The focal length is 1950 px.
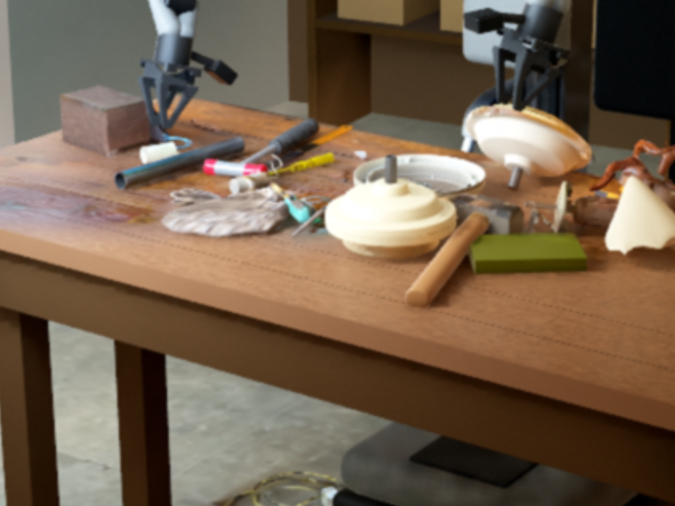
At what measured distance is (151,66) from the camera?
10.043ft

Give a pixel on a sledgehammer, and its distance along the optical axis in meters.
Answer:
(471, 216), 2.717 meters

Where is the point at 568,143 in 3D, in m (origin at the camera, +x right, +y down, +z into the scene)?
(0.341, -0.162, 2.889)

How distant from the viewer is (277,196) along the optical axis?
2.862m

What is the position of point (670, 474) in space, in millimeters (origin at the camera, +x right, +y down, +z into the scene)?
(382, 254, 2239)

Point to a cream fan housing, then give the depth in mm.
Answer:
(392, 232), 2613 mm

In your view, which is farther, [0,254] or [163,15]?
[163,15]

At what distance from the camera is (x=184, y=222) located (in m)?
2.771

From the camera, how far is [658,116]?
4.177 m

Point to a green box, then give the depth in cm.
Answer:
(548, 248), 263.1 cm

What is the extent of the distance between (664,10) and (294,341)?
183.7 cm

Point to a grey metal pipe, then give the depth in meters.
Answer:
[209,150], 3.067 meters

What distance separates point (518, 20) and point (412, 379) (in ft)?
1.802

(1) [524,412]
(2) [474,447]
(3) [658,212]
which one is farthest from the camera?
(2) [474,447]

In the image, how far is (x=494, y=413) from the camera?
236.7 cm

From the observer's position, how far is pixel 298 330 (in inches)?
99.25

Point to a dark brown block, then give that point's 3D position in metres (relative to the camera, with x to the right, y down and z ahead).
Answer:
(122, 129), at (-0.343, -0.198, 3.122)

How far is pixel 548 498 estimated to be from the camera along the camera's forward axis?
3299 mm

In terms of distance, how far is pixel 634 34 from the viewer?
163.16 inches

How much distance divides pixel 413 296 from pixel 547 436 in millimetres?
271

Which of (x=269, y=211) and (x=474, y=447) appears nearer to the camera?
(x=269, y=211)

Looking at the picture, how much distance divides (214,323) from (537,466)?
99.8 cm
